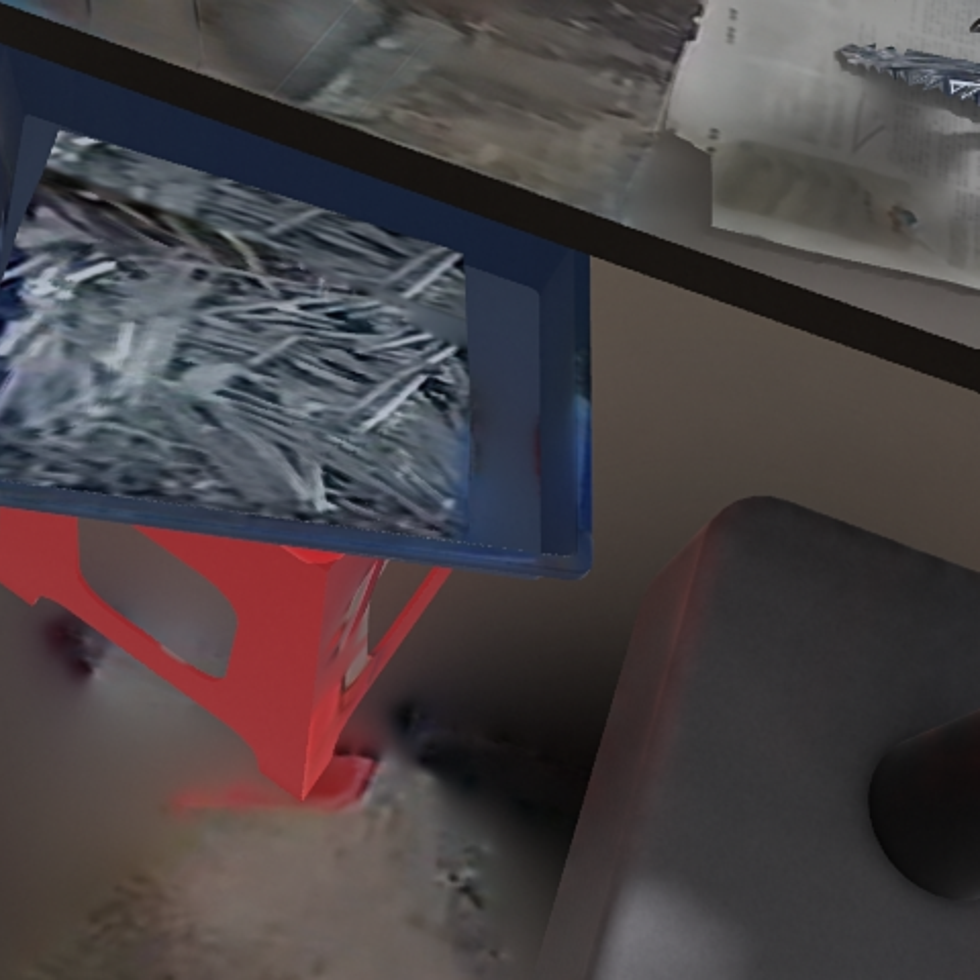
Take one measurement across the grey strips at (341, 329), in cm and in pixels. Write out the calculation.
Physical size ≈ 25.2 cm
Edge pixels: (134, 250), (469, 378)
Size in pixels = √((469 - 134)² + (378 - 250)²) = 359 px
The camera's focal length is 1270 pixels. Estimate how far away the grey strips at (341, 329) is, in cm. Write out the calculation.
Depth = focal length · physical size / size in pixels = 1270 · 25.2 / 359 = 89.1 cm
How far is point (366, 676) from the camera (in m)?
1.18
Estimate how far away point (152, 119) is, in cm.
91.7
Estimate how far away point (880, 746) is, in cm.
103.5
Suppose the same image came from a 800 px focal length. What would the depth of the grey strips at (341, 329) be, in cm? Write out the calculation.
Depth = focal length · physical size / size in pixels = 800 · 25.2 / 359 = 56.2 cm
